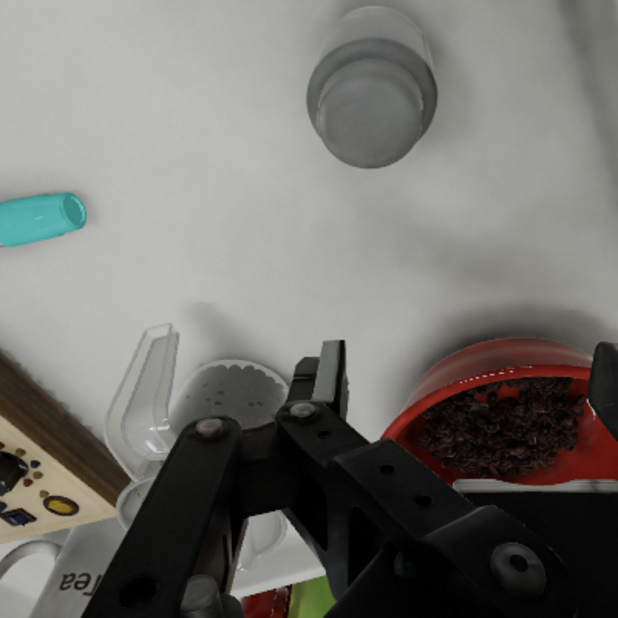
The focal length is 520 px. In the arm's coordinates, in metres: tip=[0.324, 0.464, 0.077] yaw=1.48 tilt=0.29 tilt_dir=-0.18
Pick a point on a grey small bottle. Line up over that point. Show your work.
Grey small bottle: at (365, 104)
Spot straight below the gripper: (438, 211)
Gap right in the image: about -0.033 m
Gap up in the image: about 0.069 m
Image right, in the arm's axes = (cos(yaw), sin(yaw)) = (cos(1.48), sin(1.48)) = (0.091, 0.996)
Image up, in the arm's axes = (-sin(yaw), cos(yaw)) = (-0.996, 0.091)
Move = gap right * image right + gap up * image up = -0.033 * (0.091, 0.996) + 0.069 * (-0.996, 0.091) = (-0.072, -0.027) m
New position = tip + move = (0.324, 0.464) + (-0.072, -0.027) = (0.252, 0.437) m
Length of the move = sqrt((-0.072)^2 + (-0.027)^2) = 0.077 m
Lined up before the move (within 0.02 m)? 0.077 >= 0.02, so no
